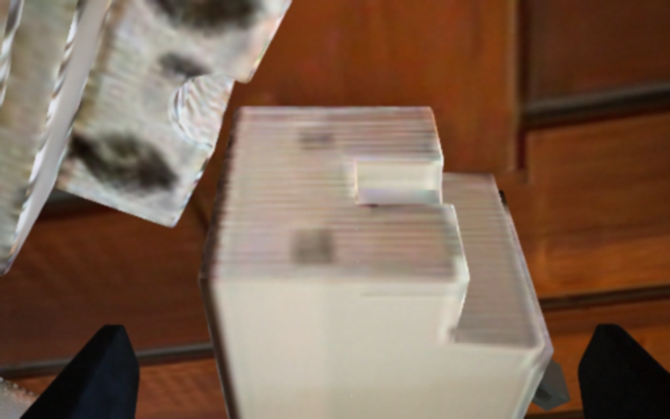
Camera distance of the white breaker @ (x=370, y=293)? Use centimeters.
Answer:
around 8.0 centimeters
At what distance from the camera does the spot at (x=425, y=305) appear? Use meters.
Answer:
around 0.082 meters
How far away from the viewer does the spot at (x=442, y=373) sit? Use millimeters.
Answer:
around 93 millimeters
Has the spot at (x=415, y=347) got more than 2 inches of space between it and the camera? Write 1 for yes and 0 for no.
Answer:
1
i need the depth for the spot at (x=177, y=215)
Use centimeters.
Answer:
around 7.3 centimeters
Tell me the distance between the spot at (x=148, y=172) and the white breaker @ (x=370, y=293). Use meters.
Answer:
around 0.031 meters
